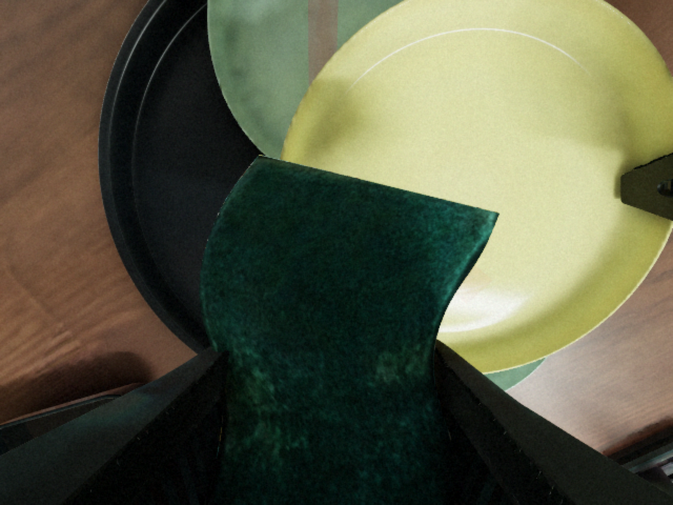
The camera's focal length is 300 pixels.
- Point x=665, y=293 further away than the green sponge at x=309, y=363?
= Yes
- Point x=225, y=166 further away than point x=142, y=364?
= No
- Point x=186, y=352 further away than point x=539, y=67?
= Yes
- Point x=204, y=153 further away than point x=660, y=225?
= Yes
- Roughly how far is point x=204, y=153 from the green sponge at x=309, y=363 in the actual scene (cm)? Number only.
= 22.6
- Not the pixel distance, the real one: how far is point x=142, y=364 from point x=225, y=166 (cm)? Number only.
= 21.4
